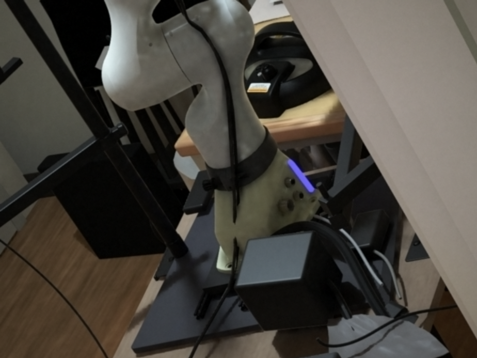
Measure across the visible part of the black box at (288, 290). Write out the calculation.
Actual size: about 14.5 cm
Edges: (283, 234), (293, 328)
Size in the image = sqrt((293 - 283)^2 + (328 - 234)^2) = 95 px
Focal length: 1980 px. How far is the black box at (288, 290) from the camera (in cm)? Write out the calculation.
Distance from the camera = focal length * actual size / size in the image = 1980 * 14.5 / 95 = 302.2 cm
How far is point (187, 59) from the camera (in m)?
3.067
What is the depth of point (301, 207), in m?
3.226
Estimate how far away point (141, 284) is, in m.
4.950
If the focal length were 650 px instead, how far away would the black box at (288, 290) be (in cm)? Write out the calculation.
Distance from the camera = focal length * actual size / size in the image = 650 * 14.5 / 95 = 99.2 cm
